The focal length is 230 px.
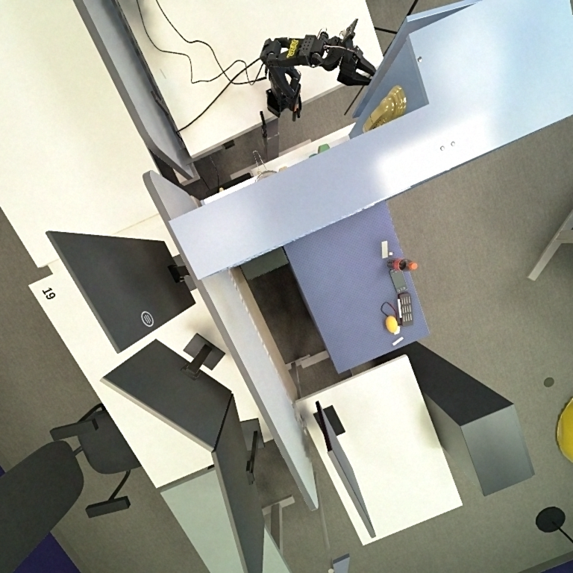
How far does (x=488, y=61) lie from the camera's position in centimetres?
41.6

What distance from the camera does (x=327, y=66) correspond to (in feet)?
1.934

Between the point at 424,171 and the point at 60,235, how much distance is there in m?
0.821

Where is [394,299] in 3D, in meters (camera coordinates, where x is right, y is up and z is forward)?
(0.615, -0.074, 1.326)

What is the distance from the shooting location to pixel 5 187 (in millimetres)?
1144

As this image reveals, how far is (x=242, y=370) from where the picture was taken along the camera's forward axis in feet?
2.627

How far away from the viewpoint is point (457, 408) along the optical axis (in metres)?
1.225

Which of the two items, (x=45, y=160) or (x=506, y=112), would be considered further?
(x=45, y=160)

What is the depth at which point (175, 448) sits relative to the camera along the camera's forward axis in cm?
139.8

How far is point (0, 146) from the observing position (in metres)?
1.116

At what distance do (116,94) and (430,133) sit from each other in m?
1.416

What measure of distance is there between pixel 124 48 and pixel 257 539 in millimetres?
2120

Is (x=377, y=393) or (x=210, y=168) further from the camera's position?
(x=210, y=168)

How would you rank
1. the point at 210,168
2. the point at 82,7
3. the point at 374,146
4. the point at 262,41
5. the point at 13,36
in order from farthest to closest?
the point at 210,168 → the point at 13,36 → the point at 262,41 → the point at 82,7 → the point at 374,146

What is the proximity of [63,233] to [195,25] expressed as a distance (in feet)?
2.814

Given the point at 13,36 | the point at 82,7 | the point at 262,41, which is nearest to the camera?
the point at 82,7

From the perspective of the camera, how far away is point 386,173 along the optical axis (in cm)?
43.8

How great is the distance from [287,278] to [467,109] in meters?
1.642

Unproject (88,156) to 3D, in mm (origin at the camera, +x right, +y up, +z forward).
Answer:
(-970, 638, 1139)

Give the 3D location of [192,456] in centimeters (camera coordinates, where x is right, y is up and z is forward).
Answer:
(-57.2, -103.0, 141.0)

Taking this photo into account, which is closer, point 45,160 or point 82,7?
point 82,7

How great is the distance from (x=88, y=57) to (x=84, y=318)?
1.256 metres

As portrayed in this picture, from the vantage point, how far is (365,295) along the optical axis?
51.77 inches
